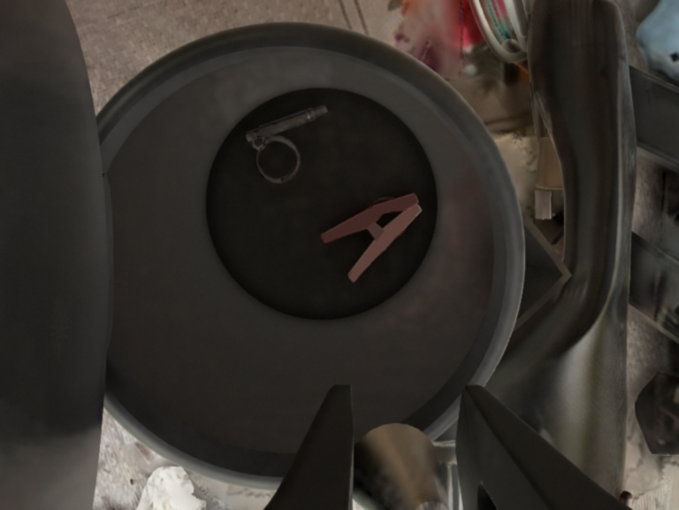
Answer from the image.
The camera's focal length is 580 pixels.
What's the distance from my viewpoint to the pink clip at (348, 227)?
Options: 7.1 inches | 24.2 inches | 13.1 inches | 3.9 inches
13.1 inches
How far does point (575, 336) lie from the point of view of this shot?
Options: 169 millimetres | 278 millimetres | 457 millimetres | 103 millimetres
278 millimetres
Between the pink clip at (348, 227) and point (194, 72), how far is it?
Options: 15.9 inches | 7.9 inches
7.9 inches
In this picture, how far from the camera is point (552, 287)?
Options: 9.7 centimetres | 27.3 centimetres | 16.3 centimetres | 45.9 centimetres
16.3 centimetres
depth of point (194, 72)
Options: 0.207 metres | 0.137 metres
0.137 metres
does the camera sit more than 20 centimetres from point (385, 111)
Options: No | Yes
Yes
